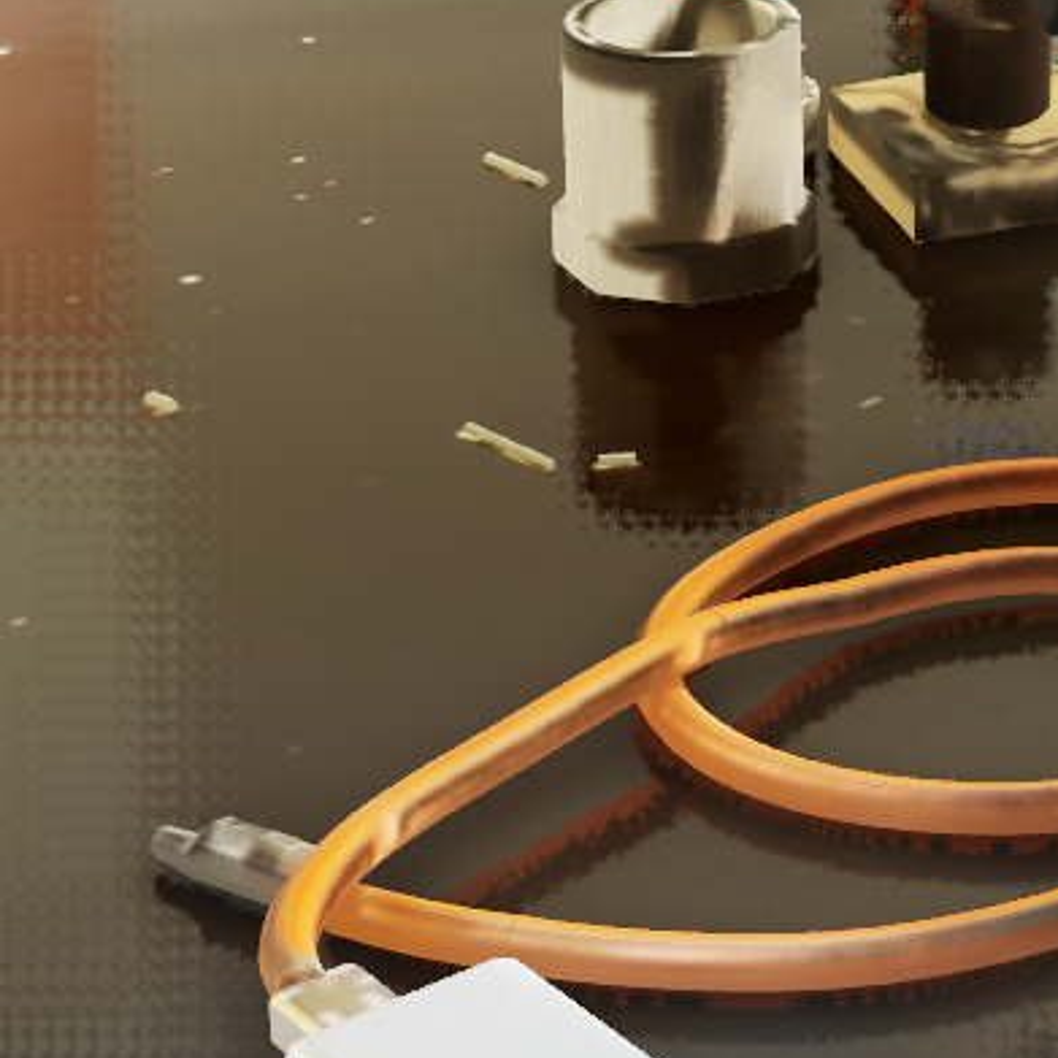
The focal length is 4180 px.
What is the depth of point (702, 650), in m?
0.752
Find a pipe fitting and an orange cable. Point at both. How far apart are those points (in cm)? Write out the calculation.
Pipe fitting: pixel (629, 225), depth ~ 94.1 cm
Orange cable: pixel (650, 667), depth ~ 74.3 cm
Difference across the image ~ 7.4 cm
Depth difference = 94.1 - 74.3 = 19.8 cm
Distance = sqrt(difference across the image**2 + depth difference**2) = sqrt(7.4**2 + 19.8**2) = 21.1 cm
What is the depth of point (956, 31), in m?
0.994
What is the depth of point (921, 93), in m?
1.028
